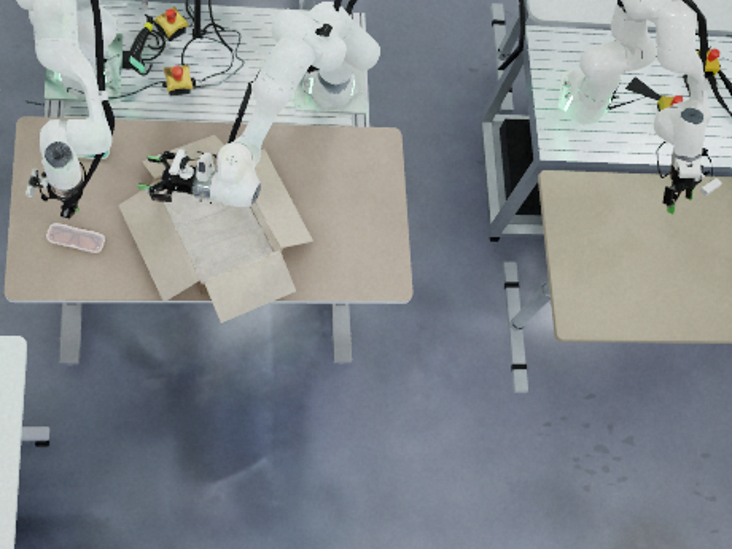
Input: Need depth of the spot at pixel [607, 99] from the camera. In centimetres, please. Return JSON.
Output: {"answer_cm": 361}
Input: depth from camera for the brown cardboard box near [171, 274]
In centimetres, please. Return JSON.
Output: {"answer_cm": 308}
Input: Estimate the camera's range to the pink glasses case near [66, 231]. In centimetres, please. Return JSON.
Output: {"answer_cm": 311}
